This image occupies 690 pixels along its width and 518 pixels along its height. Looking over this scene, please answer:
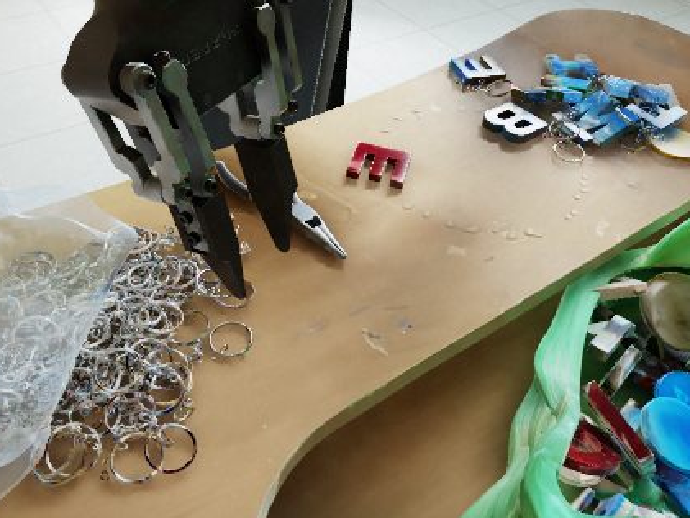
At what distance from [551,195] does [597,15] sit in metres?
0.351

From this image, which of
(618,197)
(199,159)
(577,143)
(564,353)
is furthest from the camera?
(577,143)

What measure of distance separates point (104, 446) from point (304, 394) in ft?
0.332

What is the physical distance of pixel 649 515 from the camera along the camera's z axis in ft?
1.068

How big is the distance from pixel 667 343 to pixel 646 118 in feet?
0.651

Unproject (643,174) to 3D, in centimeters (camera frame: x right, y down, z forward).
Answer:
(23.2, -6.6, 47.4)

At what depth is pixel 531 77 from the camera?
0.570 m

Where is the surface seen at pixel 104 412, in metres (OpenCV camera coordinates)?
(-0.118, 0.075, 0.288)

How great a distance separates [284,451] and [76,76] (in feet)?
0.631

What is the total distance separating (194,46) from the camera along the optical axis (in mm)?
207

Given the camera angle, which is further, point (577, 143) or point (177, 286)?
point (577, 143)

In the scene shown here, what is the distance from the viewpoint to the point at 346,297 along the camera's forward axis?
1.190 feet

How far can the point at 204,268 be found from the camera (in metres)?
0.370

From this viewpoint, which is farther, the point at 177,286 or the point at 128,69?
the point at 177,286

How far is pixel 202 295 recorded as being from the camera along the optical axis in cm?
34.7

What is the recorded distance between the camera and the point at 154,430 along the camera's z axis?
0.935ft

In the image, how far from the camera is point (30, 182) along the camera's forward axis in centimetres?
153.9
